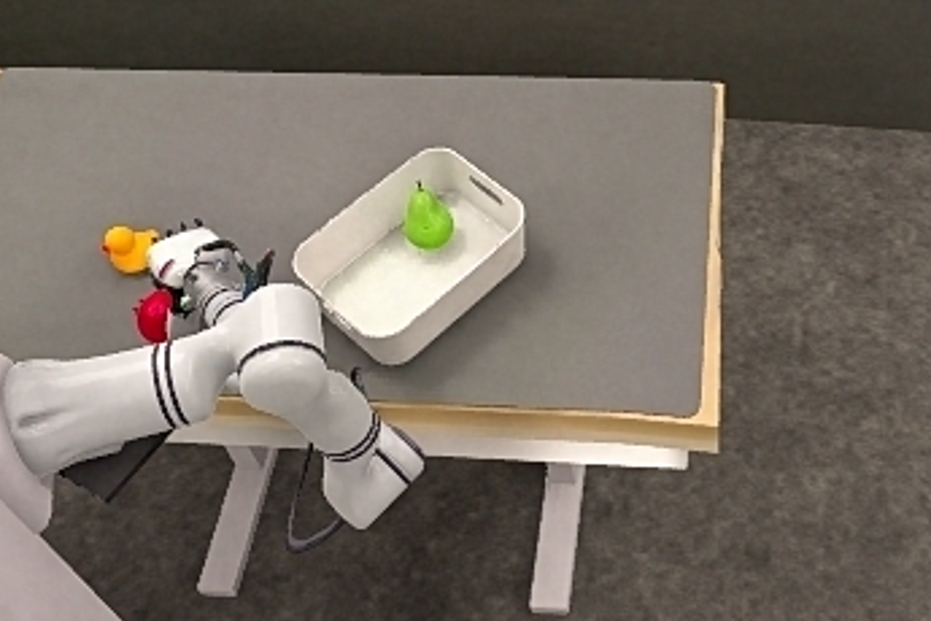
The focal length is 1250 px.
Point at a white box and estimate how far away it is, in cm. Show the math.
Location: (387, 284)
Endpoints: (334, 320), (495, 181)
Apparent size = √((495 - 334)² + (320 - 181)²) = 213 px
True size ≈ 29.7 cm
Distance = focal length · true size / apparent size = 1250 · 29.7 / 213 = 174.3 cm
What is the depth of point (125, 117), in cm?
201.5
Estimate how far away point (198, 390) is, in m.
1.18
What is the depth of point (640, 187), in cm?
187.6
